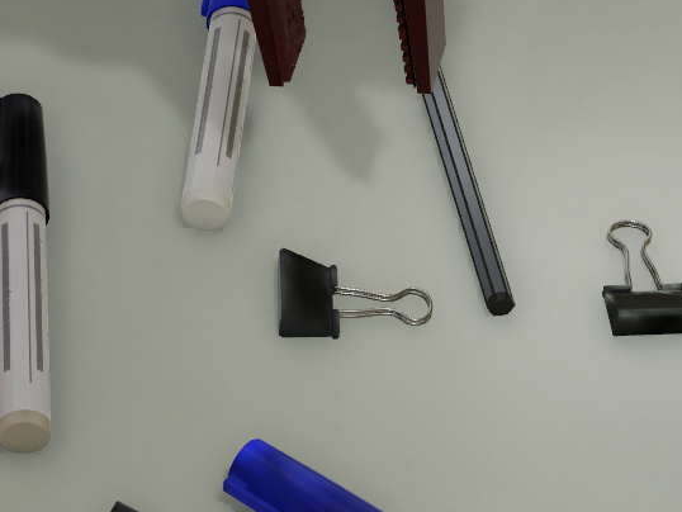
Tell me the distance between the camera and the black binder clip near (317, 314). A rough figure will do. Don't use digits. Eighty-nine centimetres
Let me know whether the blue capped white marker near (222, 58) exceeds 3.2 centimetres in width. No
